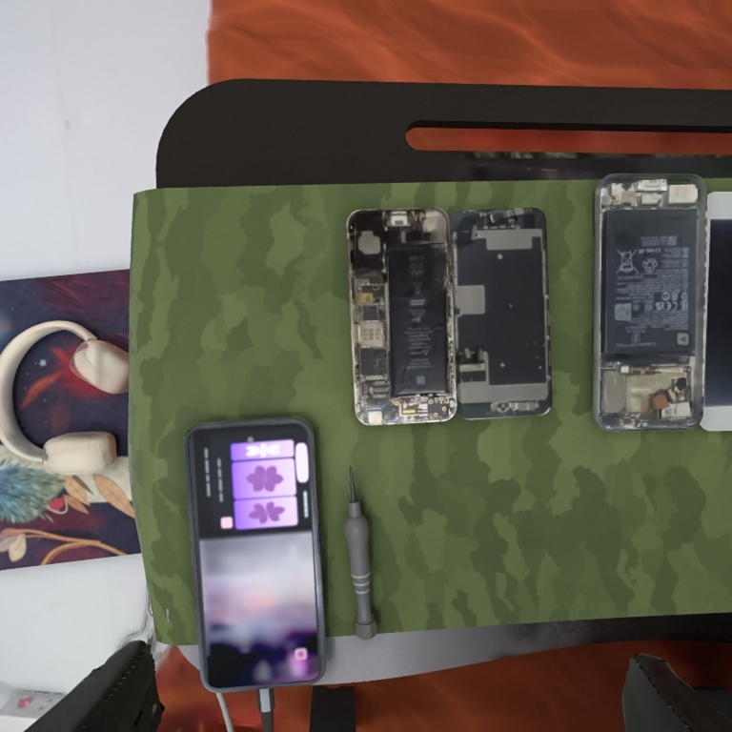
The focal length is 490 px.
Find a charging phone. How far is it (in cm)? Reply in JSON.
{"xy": [263, 629], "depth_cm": 31.2}
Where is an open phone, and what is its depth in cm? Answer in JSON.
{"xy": [417, 330], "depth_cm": 31.5}
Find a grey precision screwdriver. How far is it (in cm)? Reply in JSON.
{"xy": [361, 575], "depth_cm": 31.2}
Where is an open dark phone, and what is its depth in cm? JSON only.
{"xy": [637, 256], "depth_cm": 31.7}
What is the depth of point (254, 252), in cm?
31.4
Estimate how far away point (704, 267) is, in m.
0.320
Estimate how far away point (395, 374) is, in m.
0.316
